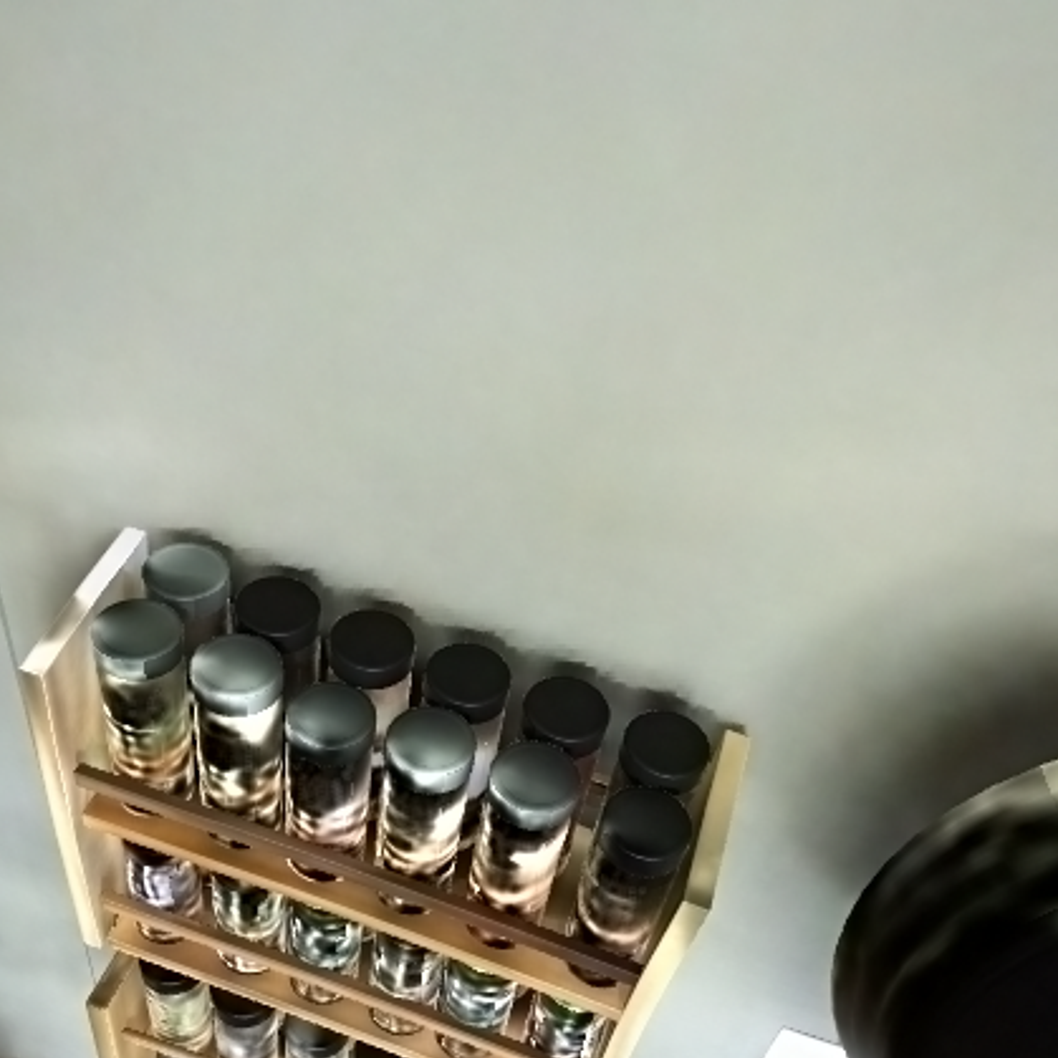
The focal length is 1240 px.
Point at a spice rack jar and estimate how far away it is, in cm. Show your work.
Location: (640, 879)
Opposite edges: (588, 853), (671, 884)
Size in the image = sqrt((671 - 588)^2 + (884 - 853)^2) = 89 px
Actual size: about 3.9 cm
Depth = focal length * actual size / size in the image = 1240 * 3.9 / 89 = 54.3 cm
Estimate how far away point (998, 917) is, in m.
0.425
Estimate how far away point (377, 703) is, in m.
0.581
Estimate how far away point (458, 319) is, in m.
0.487
